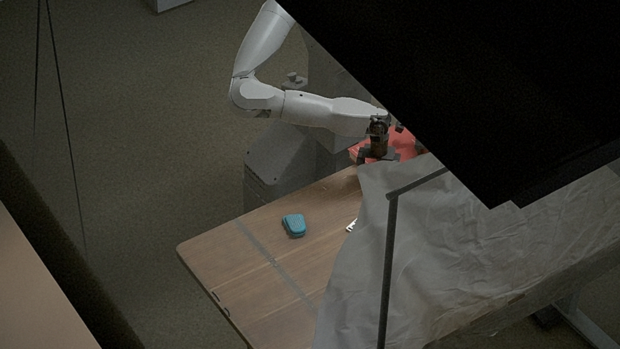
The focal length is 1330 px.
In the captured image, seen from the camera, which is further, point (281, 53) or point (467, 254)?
point (281, 53)

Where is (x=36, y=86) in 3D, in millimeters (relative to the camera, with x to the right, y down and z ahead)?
(-1014, -324, 4927)

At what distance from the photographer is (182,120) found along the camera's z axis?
5868 mm

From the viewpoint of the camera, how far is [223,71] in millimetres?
6109

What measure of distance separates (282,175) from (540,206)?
1513 millimetres

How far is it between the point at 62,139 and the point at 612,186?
8.825ft

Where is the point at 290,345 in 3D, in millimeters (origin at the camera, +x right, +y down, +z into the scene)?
(-57, 499, 3880)

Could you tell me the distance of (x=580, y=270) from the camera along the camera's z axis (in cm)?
415.9

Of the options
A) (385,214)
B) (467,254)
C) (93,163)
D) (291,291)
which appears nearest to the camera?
(385,214)

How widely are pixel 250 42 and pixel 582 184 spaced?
113.2 cm

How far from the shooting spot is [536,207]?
3.764 m

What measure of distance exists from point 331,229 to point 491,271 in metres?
0.605

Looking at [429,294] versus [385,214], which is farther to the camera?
[429,294]

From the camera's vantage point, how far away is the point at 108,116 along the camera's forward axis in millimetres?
5876

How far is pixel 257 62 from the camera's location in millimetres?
4184

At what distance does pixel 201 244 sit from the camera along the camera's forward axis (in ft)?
13.645

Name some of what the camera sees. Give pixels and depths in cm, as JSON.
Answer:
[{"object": "teal case", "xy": [298, 226], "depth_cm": 418.9}]

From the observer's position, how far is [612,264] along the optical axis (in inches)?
168.26
